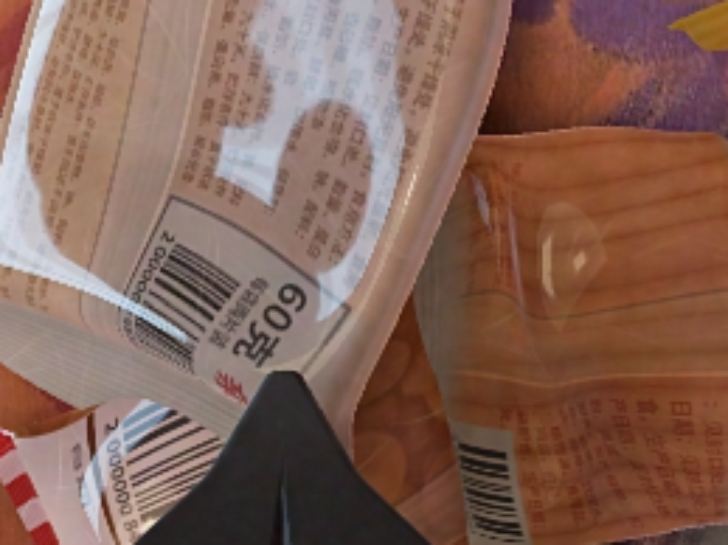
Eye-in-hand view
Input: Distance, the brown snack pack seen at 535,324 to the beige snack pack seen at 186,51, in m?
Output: Roughly 0.086 metres in a straight line.
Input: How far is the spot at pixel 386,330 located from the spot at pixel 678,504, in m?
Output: Around 0.079 metres.
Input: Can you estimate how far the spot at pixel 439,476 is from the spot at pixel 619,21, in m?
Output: I'd say 0.103 metres.
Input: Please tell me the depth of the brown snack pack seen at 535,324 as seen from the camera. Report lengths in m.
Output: Depth: 0.164 metres.
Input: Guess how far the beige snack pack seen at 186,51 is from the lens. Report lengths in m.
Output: That's 0.152 metres.
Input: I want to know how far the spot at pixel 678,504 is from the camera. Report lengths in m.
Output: Looks like 0.168 metres.
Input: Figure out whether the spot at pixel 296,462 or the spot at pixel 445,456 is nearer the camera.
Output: The spot at pixel 296,462, by the look of it.
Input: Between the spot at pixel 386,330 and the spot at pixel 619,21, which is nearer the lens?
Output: The spot at pixel 386,330, I think.
